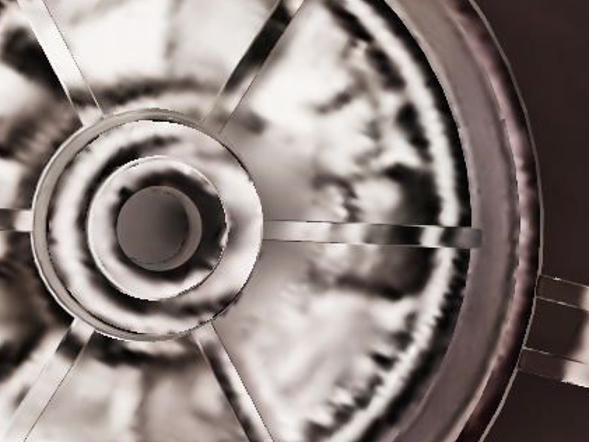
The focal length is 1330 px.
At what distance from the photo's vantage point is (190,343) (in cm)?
27.3

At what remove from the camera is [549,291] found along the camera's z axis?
10.12 inches

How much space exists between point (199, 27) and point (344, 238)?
2.08 inches

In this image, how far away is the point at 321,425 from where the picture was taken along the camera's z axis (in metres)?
0.278

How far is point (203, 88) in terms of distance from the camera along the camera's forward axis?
0.896ft

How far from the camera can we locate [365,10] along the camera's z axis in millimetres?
279

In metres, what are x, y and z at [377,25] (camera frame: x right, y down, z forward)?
(0.017, -0.041, 0.279)

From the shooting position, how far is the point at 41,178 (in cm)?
26.4

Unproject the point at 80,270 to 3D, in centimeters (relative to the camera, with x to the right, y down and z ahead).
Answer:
(-3.9, 0.9, 24.2)

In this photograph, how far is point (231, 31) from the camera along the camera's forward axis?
27.4 cm

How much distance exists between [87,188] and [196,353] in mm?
50

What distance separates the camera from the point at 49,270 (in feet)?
0.818

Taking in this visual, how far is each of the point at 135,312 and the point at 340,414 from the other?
2.27 inches

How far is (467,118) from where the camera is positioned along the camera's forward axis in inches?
10.79

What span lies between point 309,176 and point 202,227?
0.046 metres

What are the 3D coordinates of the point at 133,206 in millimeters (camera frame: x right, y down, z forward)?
(-32, -3, 260)
